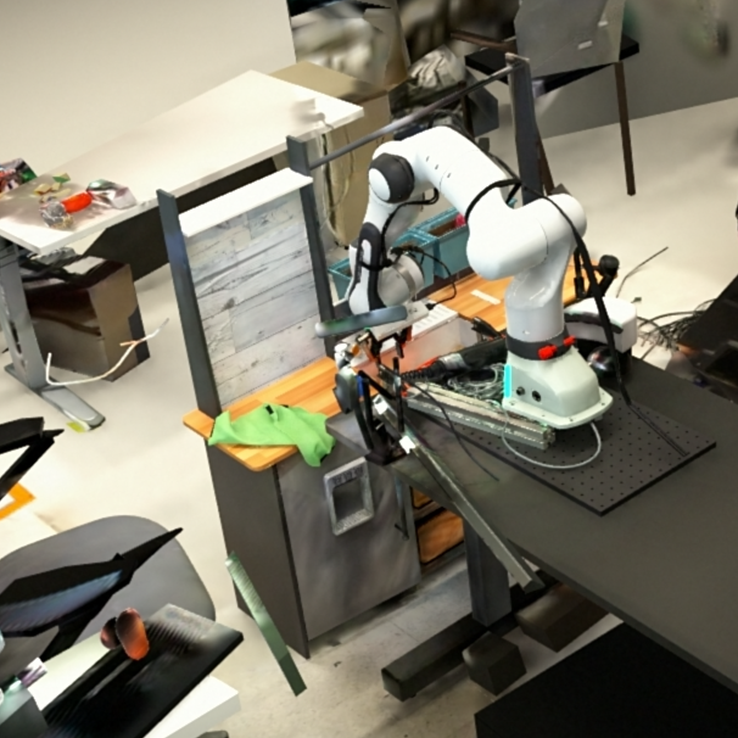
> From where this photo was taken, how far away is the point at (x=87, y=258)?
around 5.09 m
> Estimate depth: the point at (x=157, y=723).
around 2.55 m
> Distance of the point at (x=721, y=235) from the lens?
around 5.39 m
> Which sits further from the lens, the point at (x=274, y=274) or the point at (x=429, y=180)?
the point at (x=274, y=274)
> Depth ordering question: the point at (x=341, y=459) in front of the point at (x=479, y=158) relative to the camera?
no
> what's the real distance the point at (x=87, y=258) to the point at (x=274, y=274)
around 1.55 m
